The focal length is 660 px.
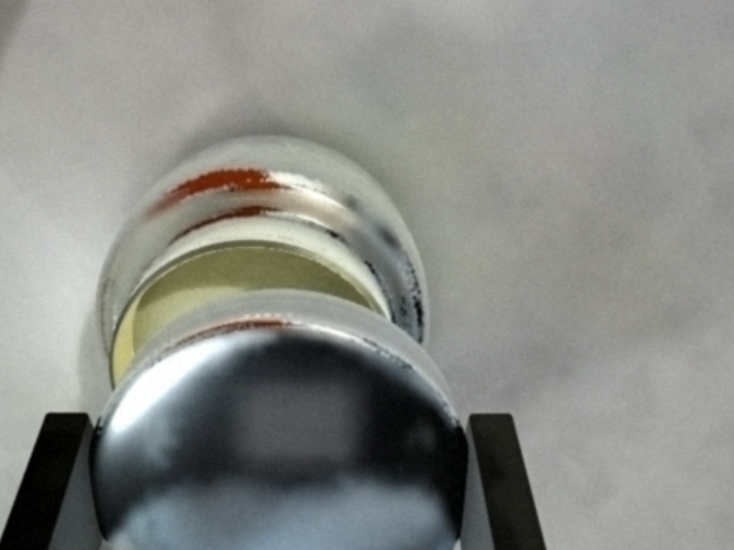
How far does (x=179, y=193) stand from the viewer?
0.447 ft

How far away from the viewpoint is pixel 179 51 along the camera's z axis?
0.164 meters

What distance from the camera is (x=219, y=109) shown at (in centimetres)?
17.0

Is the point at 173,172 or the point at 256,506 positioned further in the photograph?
the point at 173,172

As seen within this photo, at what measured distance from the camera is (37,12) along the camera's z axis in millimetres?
158

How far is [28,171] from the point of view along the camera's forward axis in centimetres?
17.1

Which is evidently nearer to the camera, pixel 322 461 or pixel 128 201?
pixel 322 461

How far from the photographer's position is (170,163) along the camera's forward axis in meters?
0.174

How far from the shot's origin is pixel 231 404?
98 millimetres

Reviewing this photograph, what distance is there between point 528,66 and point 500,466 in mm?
113

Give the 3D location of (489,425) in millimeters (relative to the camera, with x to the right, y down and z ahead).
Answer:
(19, 23, 103)

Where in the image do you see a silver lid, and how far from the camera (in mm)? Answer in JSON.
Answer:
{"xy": [240, 444], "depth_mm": 100}

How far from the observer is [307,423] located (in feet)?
0.327

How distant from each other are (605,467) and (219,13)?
18.1cm

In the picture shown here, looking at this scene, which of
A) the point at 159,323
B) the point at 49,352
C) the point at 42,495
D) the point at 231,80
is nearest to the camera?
the point at 42,495

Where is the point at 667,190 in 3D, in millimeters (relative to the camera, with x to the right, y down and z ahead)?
(82, -23, 188)

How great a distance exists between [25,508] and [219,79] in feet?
0.378

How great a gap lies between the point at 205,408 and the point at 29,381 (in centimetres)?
12.4
